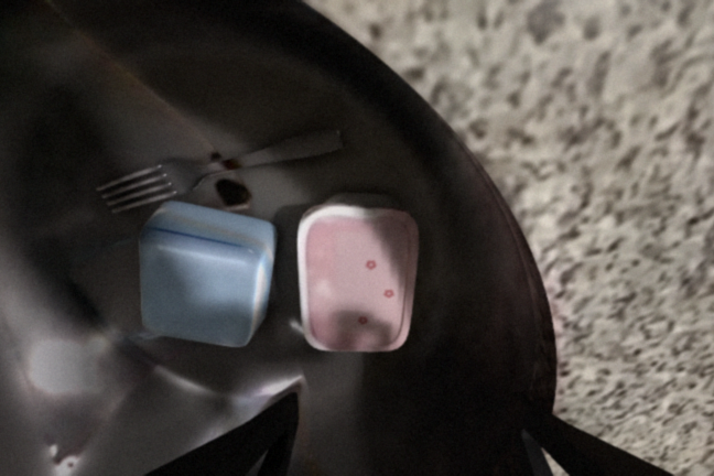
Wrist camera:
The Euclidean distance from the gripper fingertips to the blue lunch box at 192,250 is 16.7 centimetres.
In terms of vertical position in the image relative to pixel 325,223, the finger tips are further down.
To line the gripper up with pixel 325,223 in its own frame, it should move 4.4 centimetres left and 6.4 centimetres up.
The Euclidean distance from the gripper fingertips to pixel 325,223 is 10.5 centimetres.
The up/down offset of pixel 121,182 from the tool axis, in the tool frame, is 8.3 centimetres up.
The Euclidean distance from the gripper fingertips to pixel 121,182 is 23.8 centimetres.
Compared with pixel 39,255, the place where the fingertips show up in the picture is lower.
